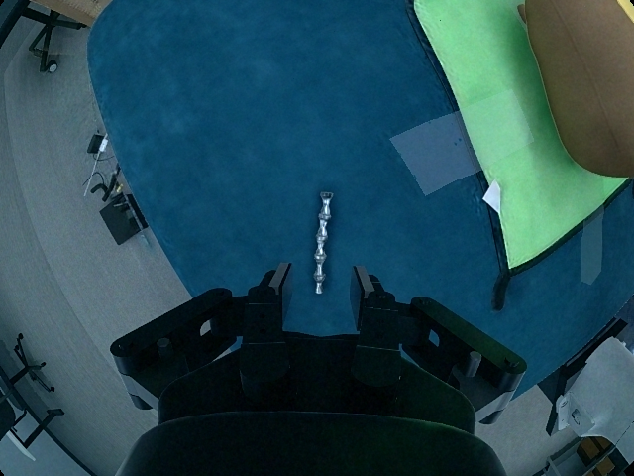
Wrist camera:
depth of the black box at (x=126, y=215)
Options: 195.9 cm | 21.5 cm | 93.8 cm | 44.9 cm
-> 93.8 cm
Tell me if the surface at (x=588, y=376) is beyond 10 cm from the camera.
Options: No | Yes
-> Yes
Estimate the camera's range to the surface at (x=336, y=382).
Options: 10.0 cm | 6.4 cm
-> 6.4 cm
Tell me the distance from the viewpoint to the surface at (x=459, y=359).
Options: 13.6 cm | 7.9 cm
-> 7.9 cm
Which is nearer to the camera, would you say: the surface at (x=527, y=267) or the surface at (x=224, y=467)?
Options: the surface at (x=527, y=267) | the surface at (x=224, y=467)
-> the surface at (x=224, y=467)
